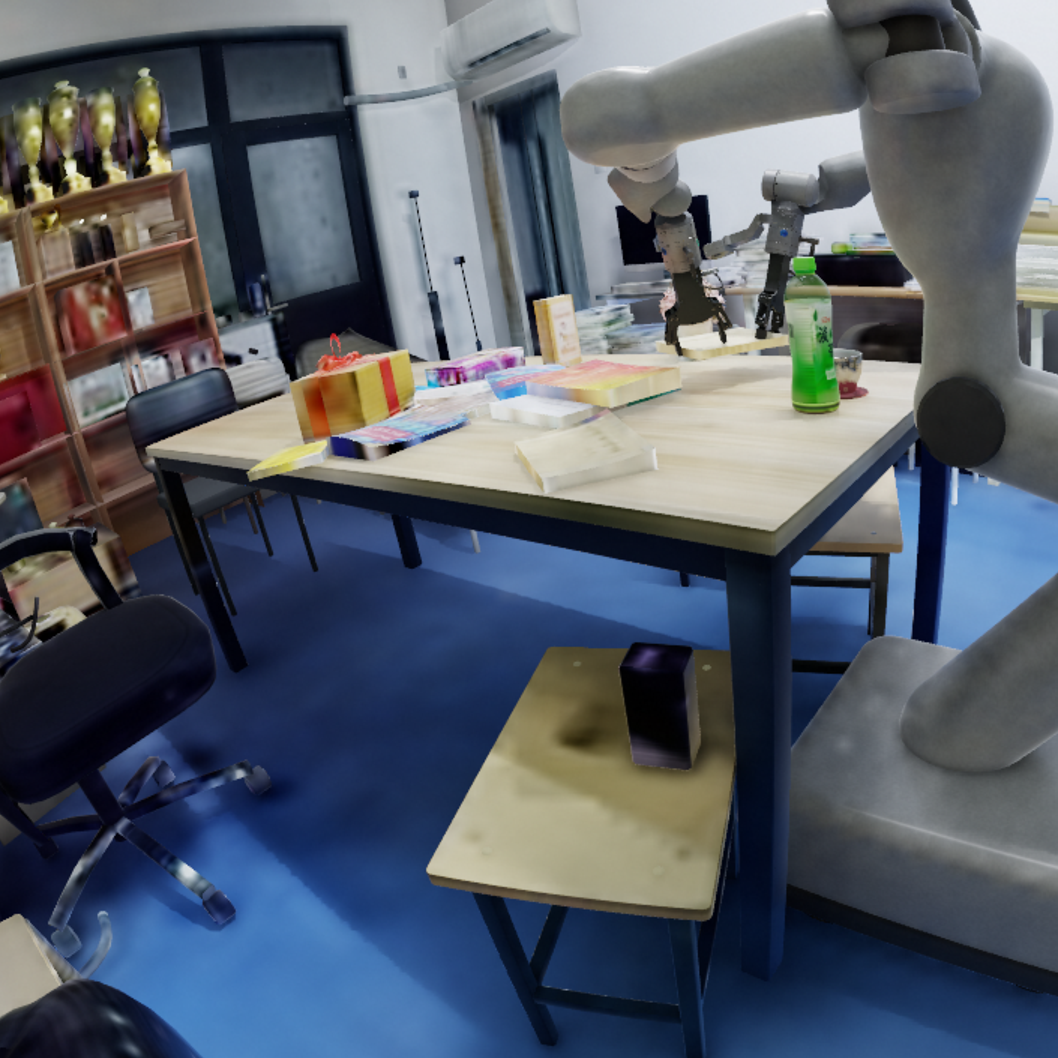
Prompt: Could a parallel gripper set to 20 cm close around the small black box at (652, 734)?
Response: Yes.

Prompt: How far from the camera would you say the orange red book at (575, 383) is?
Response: 109.9 cm.

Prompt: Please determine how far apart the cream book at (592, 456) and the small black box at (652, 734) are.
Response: 31.3 cm.

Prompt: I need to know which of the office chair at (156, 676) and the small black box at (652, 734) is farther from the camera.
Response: The office chair.

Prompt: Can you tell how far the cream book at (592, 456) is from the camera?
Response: 80.3 cm.

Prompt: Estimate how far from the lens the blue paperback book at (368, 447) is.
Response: 100.2 cm.

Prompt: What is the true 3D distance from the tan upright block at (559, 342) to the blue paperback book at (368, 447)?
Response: 62.0 cm.

